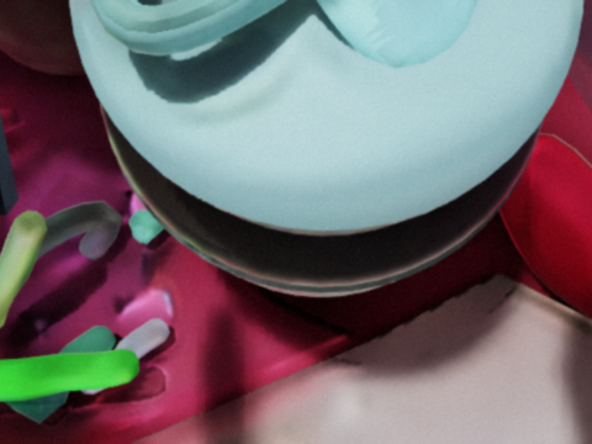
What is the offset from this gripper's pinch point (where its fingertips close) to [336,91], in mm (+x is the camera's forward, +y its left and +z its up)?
(3, -1, 4)

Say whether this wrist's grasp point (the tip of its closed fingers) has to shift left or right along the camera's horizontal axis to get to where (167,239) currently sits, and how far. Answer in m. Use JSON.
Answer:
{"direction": "left", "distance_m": 0.036}

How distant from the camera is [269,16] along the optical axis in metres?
0.088

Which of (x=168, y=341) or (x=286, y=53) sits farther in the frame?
(x=168, y=341)

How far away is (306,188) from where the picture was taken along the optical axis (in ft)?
0.284

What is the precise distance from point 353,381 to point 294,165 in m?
0.100

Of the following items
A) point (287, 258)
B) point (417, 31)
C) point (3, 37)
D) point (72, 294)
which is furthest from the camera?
point (72, 294)

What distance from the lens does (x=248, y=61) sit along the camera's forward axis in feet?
0.286

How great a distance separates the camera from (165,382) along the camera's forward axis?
0.586 feet

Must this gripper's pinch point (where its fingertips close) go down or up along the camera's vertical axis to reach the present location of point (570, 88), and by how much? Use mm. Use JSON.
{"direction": "up", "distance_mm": 23}

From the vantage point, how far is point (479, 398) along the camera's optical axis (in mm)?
173

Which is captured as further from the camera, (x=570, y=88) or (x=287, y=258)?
(x=570, y=88)

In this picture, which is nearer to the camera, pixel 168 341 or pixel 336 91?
pixel 336 91

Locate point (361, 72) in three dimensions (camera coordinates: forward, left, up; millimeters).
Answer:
(87, -8, 18)

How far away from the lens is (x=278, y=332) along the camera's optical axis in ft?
0.589

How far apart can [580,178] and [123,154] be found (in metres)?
0.106

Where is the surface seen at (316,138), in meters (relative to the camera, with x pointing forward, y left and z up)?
(0.086, -0.002, 0.010)

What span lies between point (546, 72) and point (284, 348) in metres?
0.109

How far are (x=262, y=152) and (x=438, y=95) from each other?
0.023m

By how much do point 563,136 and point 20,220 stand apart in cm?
13.3

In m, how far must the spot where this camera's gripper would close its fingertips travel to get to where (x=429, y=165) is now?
0.014

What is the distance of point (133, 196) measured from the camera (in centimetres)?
18.5

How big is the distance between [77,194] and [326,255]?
9.6 centimetres

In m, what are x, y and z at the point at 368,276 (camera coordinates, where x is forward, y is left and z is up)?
(0.116, -0.012, -0.009)

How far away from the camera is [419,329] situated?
17.6cm

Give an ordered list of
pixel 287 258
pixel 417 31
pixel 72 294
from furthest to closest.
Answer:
pixel 72 294
pixel 287 258
pixel 417 31

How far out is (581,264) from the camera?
6.49 inches
